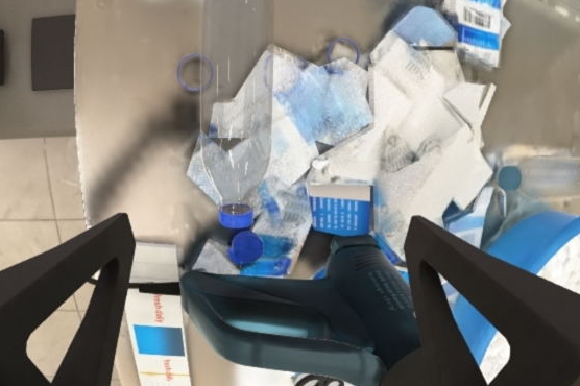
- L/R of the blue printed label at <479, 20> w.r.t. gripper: right
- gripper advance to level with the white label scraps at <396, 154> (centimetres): 22
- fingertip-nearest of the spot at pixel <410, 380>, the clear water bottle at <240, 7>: spot at pixel <410, 380>
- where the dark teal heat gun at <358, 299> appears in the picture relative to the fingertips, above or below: below
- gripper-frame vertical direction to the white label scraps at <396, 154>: down
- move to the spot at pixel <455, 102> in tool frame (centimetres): 18 right, then 5 down, then 25 forward
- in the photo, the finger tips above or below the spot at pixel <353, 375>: above
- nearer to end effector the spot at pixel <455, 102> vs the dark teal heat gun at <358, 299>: dark teal heat gun at <358, 299>
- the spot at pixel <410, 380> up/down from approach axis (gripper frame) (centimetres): 14 down
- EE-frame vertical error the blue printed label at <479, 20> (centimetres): 3 up
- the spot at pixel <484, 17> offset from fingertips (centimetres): 22 right, then 3 up, then 28 forward
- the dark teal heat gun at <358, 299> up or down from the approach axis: down
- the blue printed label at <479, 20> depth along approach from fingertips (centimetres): 28
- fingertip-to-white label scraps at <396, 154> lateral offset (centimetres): 12 right
